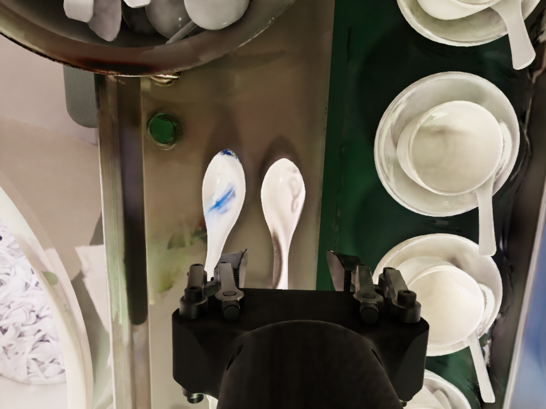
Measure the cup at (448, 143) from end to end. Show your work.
Physical span: about 7.1 cm
Edges: (431, 108), (472, 190)
Span in pixels = sqrt((472 - 431)^2 + (190 - 108)^2) = 92 px
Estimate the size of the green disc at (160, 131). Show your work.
Physical span: about 3.0 cm
Edges: (145, 131), (182, 131)
Span in pixels = 182 - 145 = 37 px
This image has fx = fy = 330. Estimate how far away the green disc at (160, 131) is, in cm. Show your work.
Depth = focal length * physical span / span in pixels = 330 * 3.0 / 37 = 26.8 cm
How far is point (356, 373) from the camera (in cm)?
7.4
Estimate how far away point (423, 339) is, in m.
0.12
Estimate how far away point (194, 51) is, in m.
0.18
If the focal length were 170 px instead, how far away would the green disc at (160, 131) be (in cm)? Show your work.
Depth = focal length * physical span / span in pixels = 170 * 3.0 / 37 = 13.8 cm
